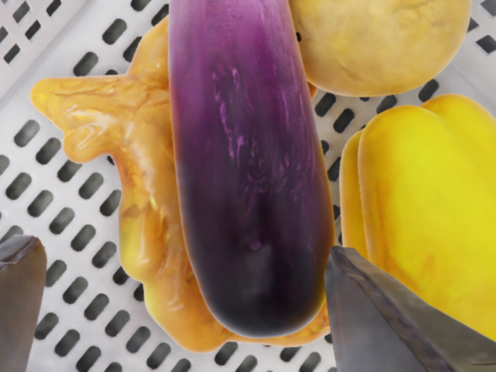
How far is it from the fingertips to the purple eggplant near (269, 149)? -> approximately 55 mm
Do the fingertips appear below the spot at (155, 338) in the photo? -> nope
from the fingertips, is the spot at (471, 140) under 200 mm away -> yep
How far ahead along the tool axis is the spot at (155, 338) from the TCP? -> approximately 32 mm
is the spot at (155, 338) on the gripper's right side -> nope
